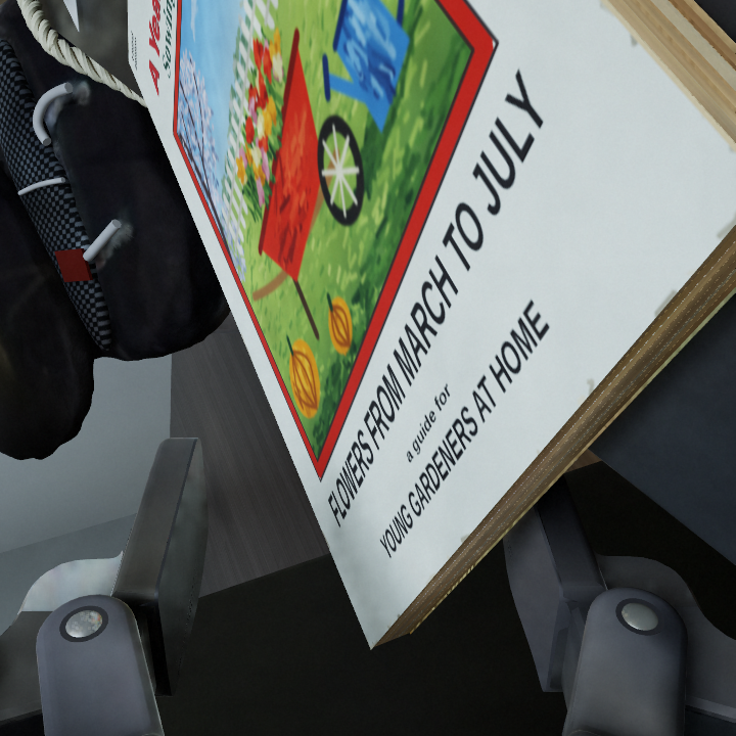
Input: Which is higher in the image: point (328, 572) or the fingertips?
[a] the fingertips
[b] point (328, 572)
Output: a
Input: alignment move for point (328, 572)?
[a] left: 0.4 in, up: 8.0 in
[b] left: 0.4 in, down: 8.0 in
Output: b
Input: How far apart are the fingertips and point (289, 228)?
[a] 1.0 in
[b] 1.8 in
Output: b
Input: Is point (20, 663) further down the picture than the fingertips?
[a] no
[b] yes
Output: b
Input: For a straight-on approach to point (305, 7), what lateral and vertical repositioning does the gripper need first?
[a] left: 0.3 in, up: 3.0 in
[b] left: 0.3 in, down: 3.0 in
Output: a
